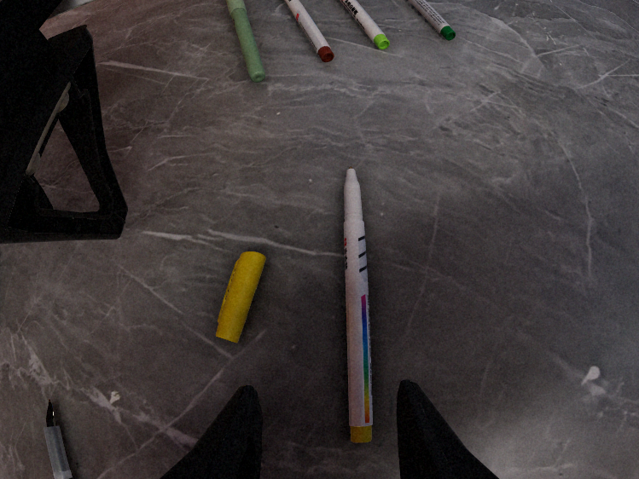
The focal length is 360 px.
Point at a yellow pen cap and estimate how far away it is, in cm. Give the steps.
Pixel: (229, 327)
Endpoints: (224, 339), (253, 251)
Size in the image = √((253 − 224)² + (339 − 251)²) = 93 px
Real size ≈ 4.1 cm
Depth = focal length × real size ÷ size in the image = 360 × 4.1 ÷ 93 = 15.9 cm
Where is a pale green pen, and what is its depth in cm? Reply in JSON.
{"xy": [240, 17], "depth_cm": 21.0}
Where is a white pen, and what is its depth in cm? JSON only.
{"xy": [362, 316], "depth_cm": 15.1}
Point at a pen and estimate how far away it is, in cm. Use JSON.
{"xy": [60, 471], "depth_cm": 13.6}
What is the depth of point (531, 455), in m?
0.14
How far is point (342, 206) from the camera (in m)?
0.18
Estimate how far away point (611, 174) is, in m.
0.17
